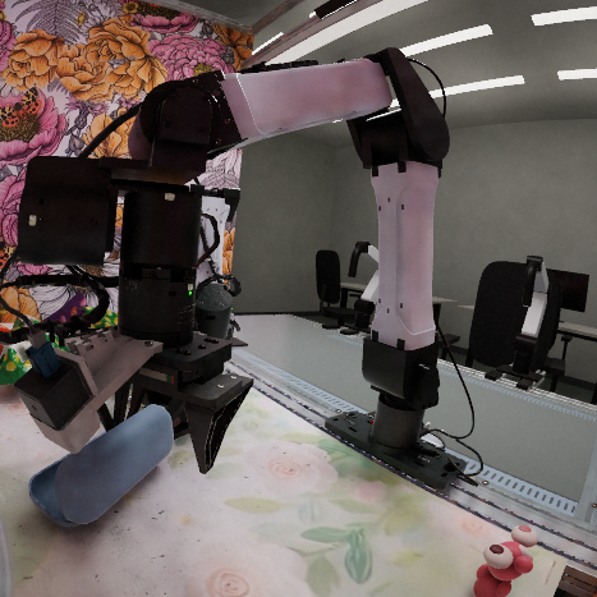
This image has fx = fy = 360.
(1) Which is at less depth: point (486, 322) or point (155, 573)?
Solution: point (155, 573)
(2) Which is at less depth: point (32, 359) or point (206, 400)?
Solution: point (32, 359)
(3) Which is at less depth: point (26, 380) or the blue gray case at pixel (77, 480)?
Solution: point (26, 380)
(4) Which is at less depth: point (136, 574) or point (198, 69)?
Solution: point (136, 574)
